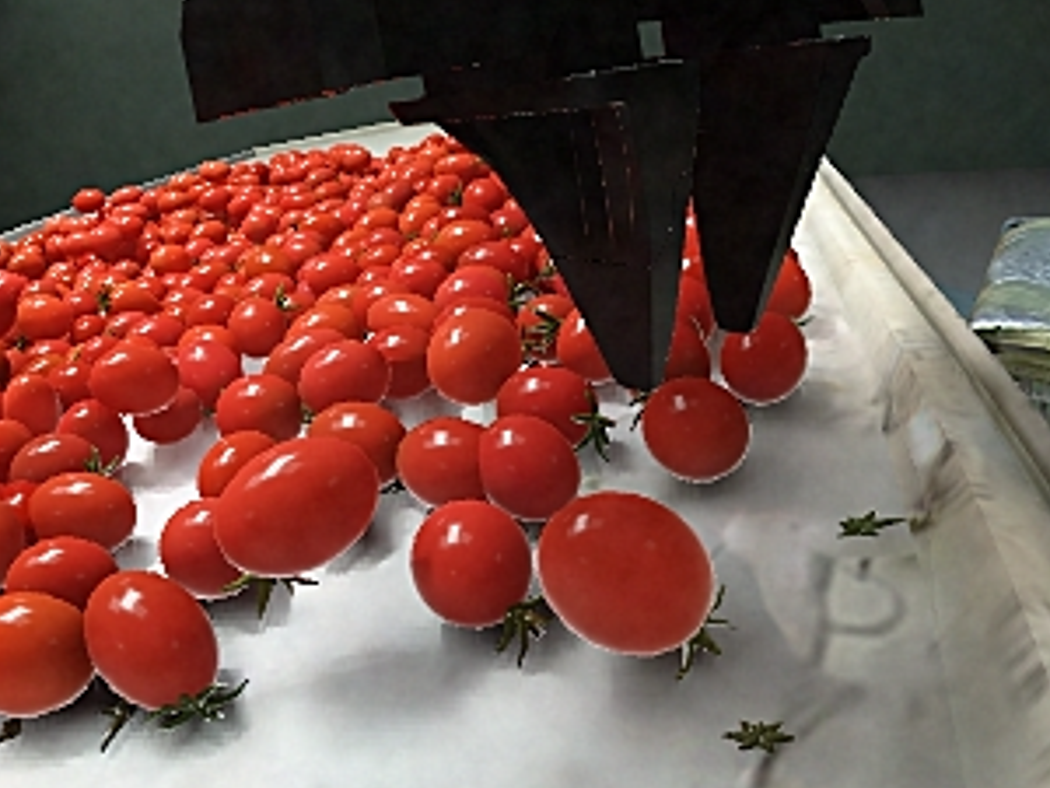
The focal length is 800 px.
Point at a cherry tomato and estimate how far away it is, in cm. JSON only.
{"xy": [698, 443], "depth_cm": 17.4}
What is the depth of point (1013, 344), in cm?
62.5
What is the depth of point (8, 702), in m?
0.128
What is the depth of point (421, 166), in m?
0.567
